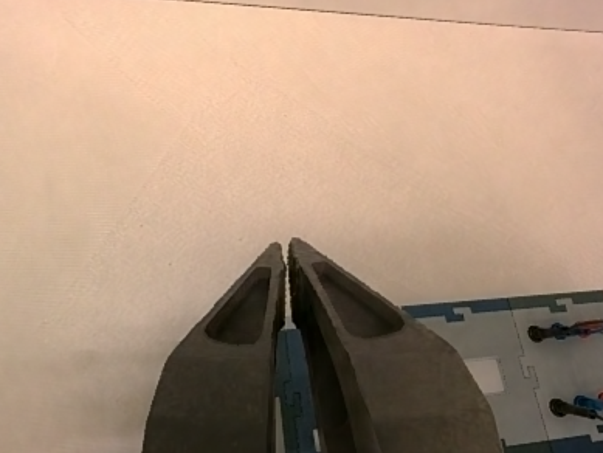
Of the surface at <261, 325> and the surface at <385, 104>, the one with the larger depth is the surface at <385, 104>.
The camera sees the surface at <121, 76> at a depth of 0.440 m.
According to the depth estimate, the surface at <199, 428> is 0.065 m from the camera.
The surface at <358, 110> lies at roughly 0.508 m from the camera.
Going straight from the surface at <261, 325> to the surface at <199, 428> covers 0.031 m.
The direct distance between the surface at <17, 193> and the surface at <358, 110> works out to 0.396 m.
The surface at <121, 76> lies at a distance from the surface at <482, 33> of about 0.502 m.
